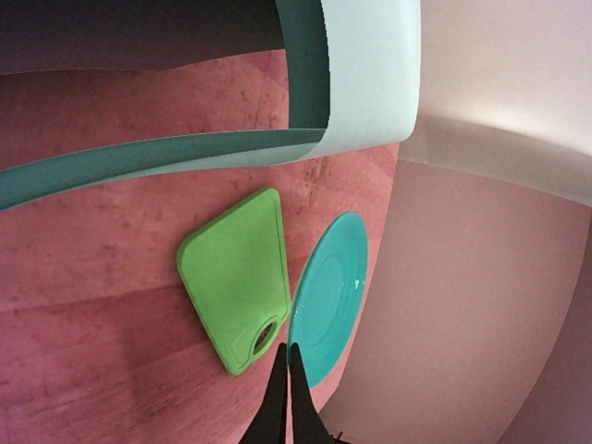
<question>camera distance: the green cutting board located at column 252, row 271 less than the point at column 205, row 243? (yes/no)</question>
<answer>No.</answer>
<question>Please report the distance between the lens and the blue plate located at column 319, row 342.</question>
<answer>Around 0.145 m.</answer>
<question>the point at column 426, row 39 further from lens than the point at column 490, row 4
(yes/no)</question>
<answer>Yes.</answer>
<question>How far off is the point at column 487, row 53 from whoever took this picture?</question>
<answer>Around 0.601 m.</answer>
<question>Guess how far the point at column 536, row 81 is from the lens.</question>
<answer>Around 0.600 m.</answer>
